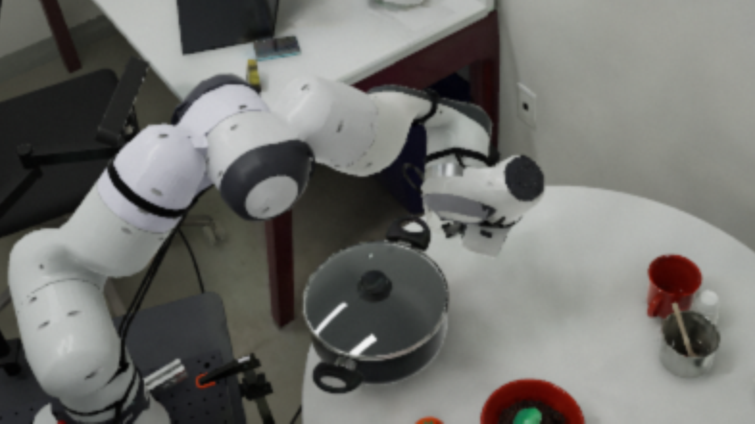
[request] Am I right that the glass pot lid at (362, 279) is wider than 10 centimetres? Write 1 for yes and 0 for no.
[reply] 1
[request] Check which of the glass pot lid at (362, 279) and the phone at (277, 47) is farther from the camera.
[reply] phone
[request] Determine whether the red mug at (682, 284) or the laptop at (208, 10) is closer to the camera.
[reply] red mug
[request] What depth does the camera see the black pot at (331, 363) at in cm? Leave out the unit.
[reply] 161
